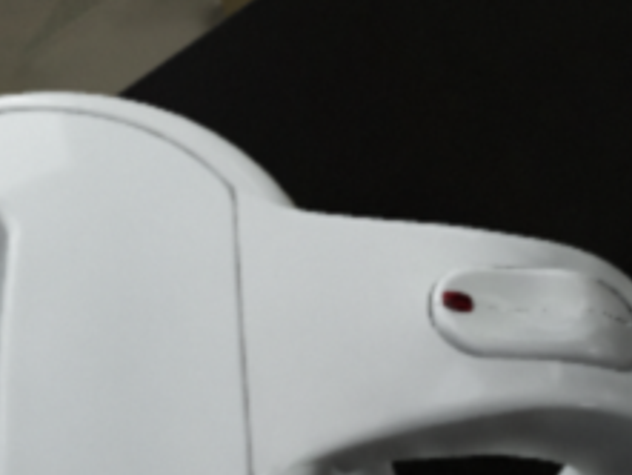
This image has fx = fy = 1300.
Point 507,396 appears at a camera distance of 19.5 cm.
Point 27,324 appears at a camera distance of 20.3 cm.
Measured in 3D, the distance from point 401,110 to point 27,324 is 24.6 cm.
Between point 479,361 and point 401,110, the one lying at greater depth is point 401,110.
